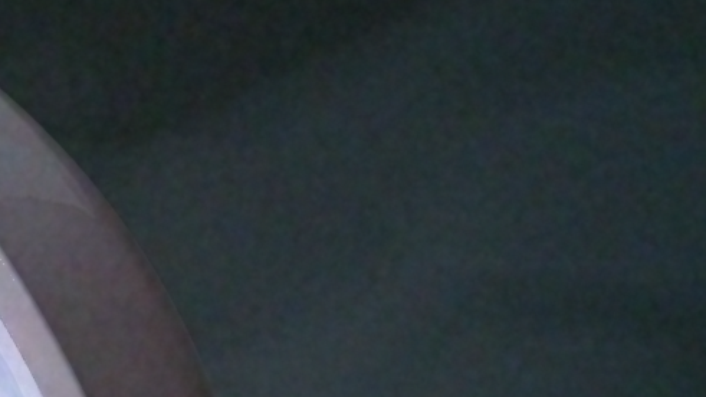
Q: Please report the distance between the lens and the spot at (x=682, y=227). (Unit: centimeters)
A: Roughly 19.8 centimeters.
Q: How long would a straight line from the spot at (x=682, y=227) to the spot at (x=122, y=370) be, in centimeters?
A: Approximately 15.7 centimeters.
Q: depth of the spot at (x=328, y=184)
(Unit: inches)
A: 8.3 inches, roughly.
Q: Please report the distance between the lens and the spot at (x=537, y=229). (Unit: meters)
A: Somewhere near 0.203 meters.
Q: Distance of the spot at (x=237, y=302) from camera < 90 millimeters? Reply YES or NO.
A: NO
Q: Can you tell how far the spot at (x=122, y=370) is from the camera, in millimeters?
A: The camera is 61 millimeters from the spot at (x=122, y=370).
